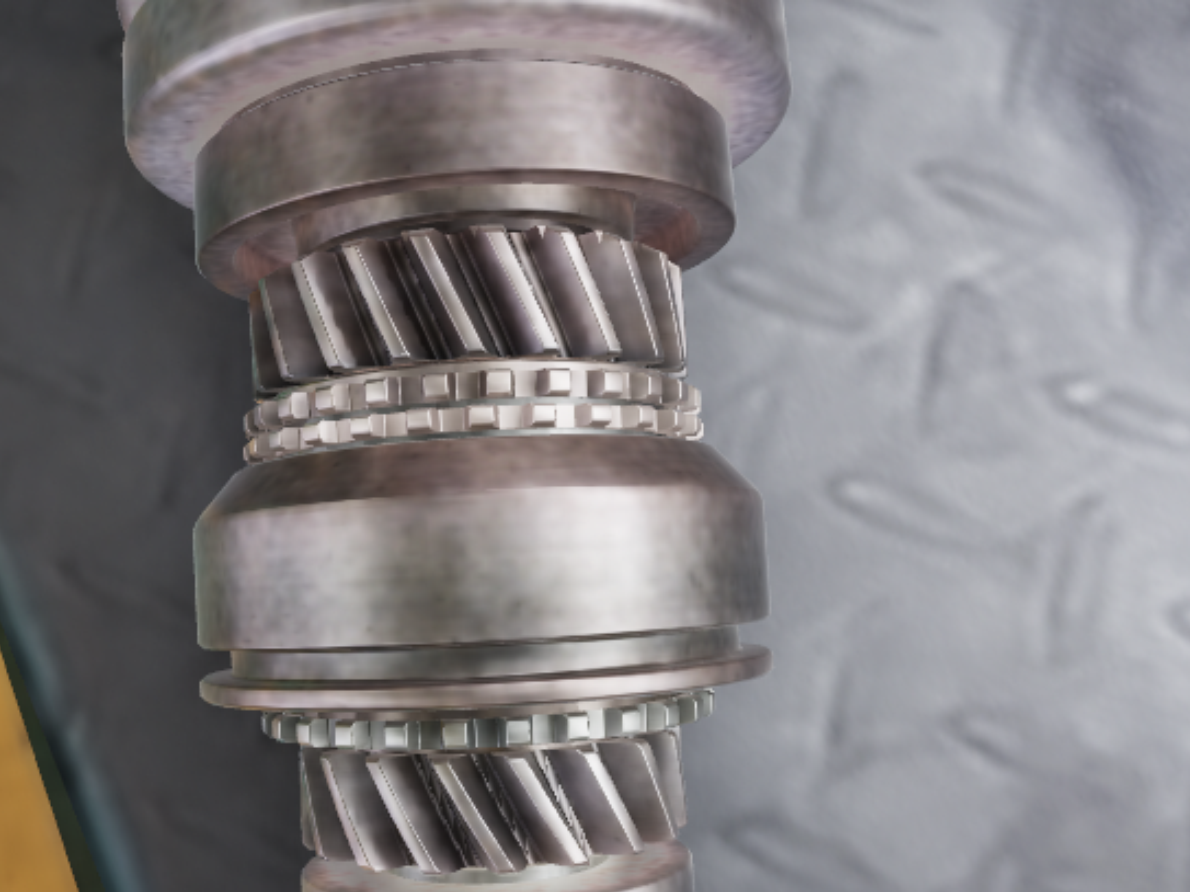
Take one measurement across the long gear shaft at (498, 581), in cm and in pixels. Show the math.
Physical size ≈ 6.3 cm
Edge pixels: (195, 581), (768, 581)
Size in pixels = 768 − 195 = 573 px
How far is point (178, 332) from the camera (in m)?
0.198
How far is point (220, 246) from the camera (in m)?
0.143
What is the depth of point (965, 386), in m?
0.193
